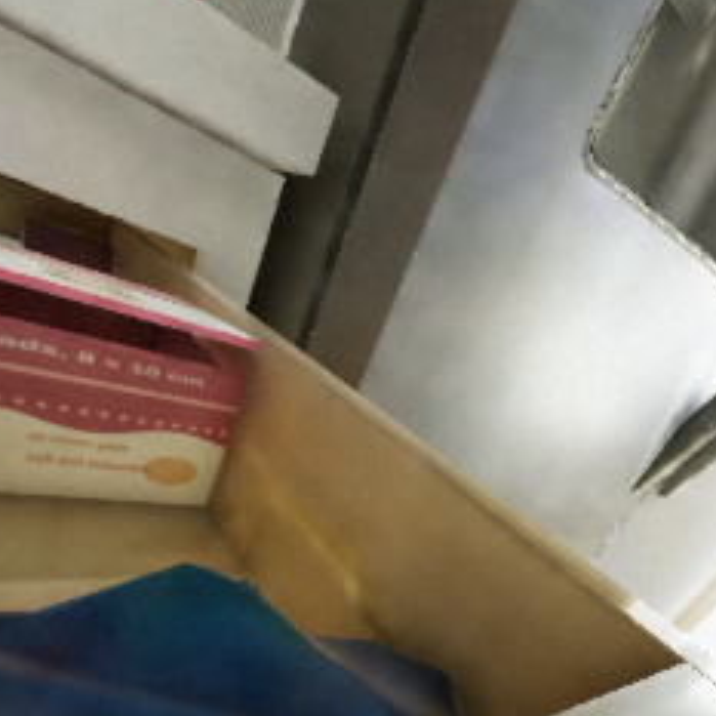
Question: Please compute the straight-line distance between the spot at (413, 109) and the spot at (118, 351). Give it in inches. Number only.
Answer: 8.1

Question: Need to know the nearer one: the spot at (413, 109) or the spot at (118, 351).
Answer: spot at (118, 351)

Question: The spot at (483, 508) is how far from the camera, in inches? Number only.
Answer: 4.7

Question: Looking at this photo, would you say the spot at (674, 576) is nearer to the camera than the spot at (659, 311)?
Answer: no

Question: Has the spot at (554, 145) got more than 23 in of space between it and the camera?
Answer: no

